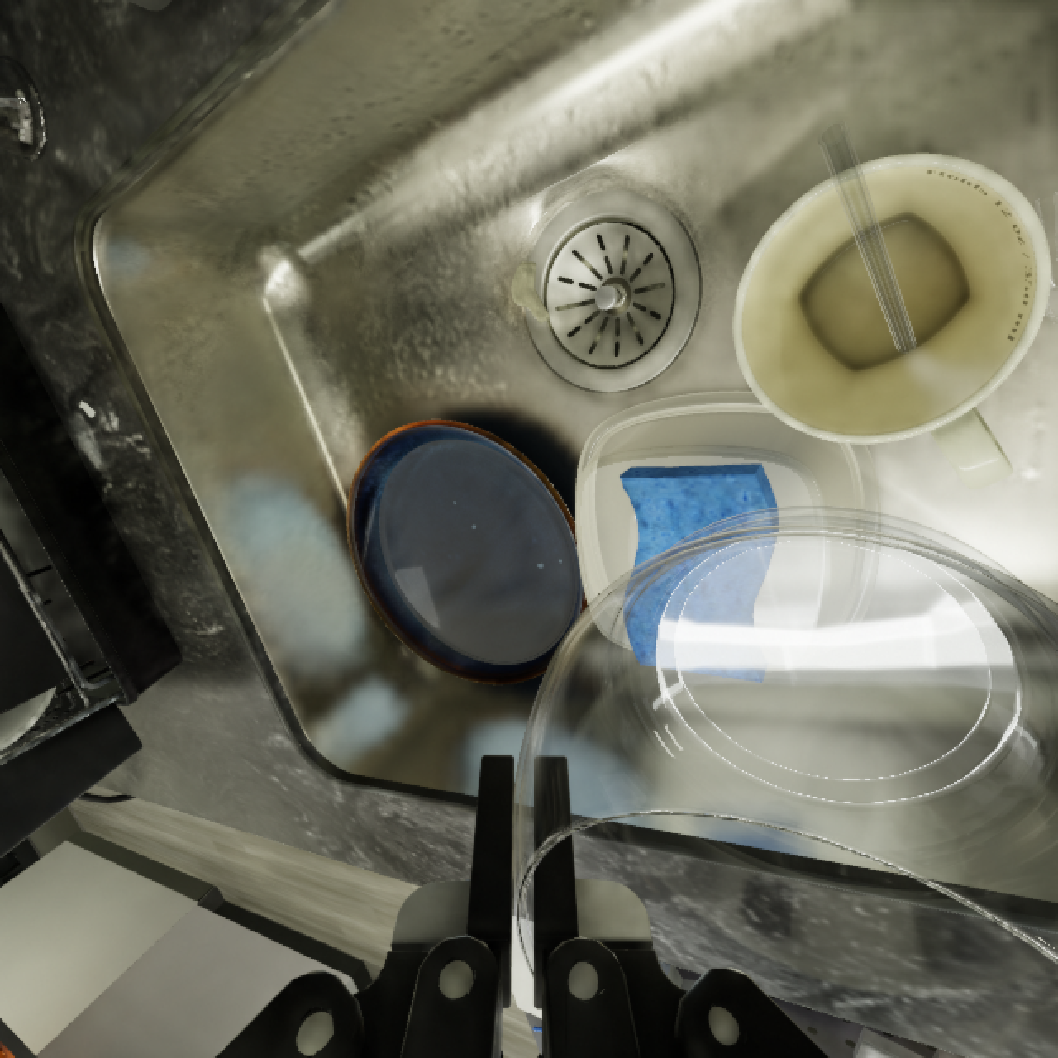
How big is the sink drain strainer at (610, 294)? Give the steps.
Actual size ≈ 8.1 cm
Endpoints: (547, 294), (672, 294)
Apparent size = 672 - 547 = 125 px
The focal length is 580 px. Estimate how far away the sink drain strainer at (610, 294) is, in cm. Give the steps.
Distance = focal length × actual size / apparent size = 580 × 8.1 / 125 = 37.6 cm
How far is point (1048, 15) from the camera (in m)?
0.226
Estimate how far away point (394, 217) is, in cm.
39.1
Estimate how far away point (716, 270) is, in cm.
31.9
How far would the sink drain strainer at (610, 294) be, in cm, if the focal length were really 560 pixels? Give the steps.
Distance = focal length × actual size / apparent size = 560 × 8.1 / 125 = 36.3 cm
